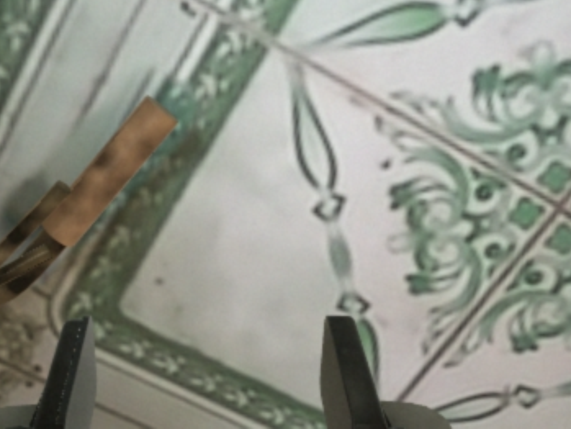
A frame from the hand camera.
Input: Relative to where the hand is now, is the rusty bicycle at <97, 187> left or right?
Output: left
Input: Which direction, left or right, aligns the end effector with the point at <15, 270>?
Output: left
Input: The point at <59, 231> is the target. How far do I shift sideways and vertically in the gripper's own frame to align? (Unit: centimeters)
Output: left: 9.0 / down: 10.6
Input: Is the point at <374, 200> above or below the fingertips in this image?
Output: Above.
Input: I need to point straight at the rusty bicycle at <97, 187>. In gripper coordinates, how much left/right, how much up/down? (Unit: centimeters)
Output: left: 6.6 / down: 7.9
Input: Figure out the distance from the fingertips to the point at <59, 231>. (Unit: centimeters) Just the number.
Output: 29.9
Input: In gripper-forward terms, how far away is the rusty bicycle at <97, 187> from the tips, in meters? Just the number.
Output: 0.270
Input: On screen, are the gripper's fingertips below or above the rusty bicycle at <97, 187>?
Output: Below.
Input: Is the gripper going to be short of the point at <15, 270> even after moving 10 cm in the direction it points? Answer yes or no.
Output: Yes.
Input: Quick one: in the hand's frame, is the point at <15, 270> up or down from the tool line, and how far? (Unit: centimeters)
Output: down: 12.2
